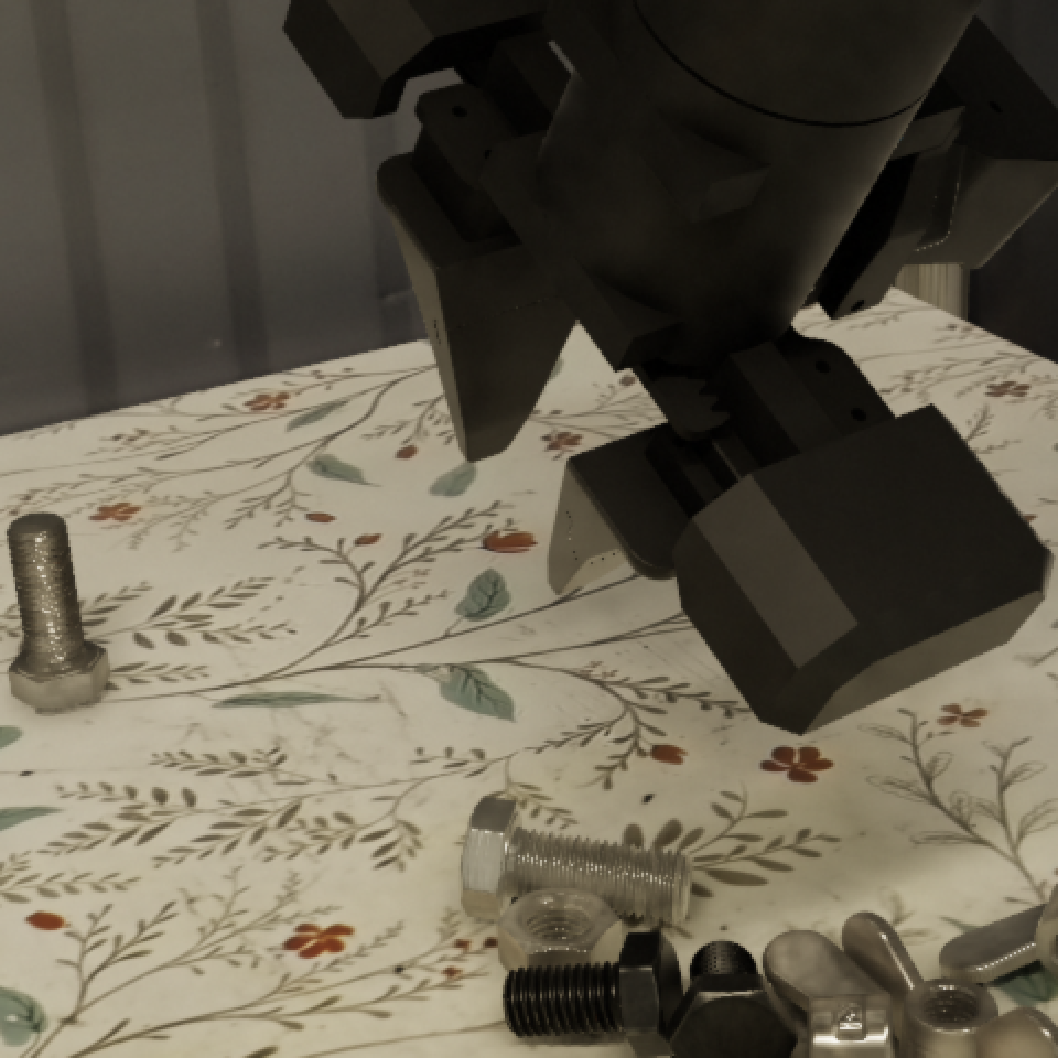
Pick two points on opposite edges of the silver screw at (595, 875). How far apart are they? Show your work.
Physical size ≈ 4.9 cm
Opposite edges: (463, 853), (689, 891)
Size in the image = sqrt((689 - 463)^2 + (891 - 853)^2) = 229 px
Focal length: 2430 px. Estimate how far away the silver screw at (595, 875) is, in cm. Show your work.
Distance = focal length * physical size / size in the image = 2430 * 4.9 / 229 = 52.0 cm
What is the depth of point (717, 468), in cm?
45.1
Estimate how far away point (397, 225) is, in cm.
48.5
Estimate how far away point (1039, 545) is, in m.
0.430
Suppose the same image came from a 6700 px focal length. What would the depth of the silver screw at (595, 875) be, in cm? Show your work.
Distance = focal length * physical size / size in the image = 6700 * 4.9 / 229 = 143.4 cm
